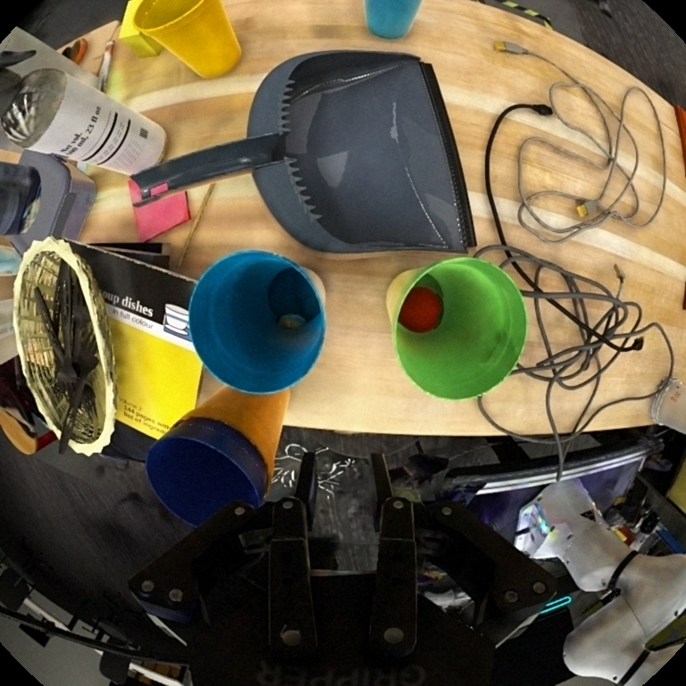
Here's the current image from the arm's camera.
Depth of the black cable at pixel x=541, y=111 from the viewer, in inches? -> 9.6 inches
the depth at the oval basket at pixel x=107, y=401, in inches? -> 9.2 inches
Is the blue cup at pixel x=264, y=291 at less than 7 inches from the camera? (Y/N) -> N
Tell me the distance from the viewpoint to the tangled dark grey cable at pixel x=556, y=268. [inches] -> 10.9 inches
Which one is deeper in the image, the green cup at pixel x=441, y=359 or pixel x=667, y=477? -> pixel x=667, y=477
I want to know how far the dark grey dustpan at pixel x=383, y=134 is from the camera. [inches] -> 10.4 inches
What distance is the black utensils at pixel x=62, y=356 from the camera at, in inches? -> 9.5 inches
